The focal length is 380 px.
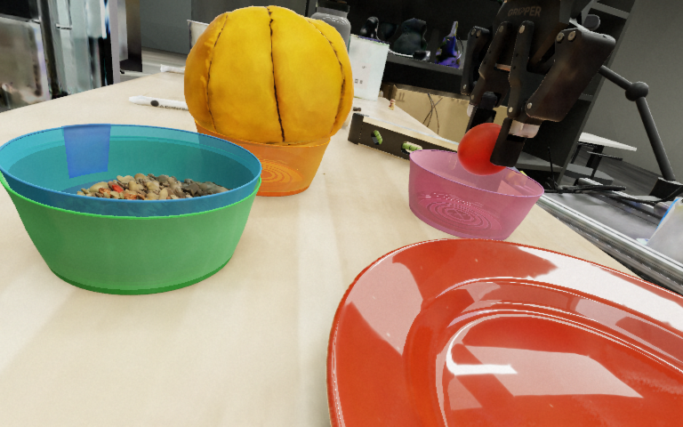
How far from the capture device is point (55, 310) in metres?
0.163

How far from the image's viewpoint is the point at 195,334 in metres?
0.165

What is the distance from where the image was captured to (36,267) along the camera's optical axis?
0.606ft

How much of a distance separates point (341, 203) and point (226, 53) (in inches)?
5.88

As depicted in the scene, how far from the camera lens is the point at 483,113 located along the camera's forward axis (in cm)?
33.5

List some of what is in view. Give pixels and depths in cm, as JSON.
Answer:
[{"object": "plush pumpkin", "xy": [226, 79], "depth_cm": 25.6}, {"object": "green bowl", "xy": [78, 256], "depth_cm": 16.0}, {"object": "small red toy", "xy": [476, 163], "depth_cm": 31.4}, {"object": "long white rod", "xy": [148, 100], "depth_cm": 52.0}]

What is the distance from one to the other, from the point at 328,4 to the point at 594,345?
781 millimetres

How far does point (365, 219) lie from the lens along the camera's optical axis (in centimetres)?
31.3

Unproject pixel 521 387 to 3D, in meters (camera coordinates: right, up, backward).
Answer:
(0.080, -0.077, -0.166)

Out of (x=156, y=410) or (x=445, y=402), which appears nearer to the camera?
(x=156, y=410)

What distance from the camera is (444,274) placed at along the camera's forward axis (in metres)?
0.217

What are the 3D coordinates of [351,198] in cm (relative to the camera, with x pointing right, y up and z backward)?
(1.0, 1.4, -35.0)

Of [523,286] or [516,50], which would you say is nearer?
[523,286]

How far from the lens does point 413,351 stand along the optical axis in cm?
16.1

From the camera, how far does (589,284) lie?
239mm

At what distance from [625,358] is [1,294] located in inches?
12.07

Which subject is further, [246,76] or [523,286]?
[246,76]

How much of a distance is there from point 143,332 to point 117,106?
43.7 centimetres
